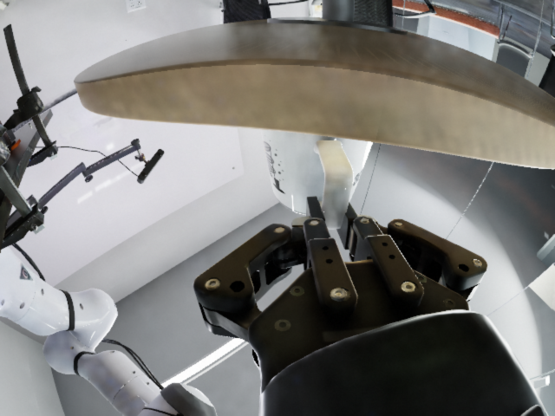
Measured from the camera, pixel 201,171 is 75.8 inches away.
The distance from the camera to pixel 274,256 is 4.9 inches.
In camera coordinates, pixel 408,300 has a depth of 2.6 inches.
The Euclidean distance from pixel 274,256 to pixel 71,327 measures 19.7 inches.
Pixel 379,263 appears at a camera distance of 3.4 inches.
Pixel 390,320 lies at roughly 2.7 inches from the camera.
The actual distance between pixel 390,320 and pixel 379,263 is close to 1.0 inches.
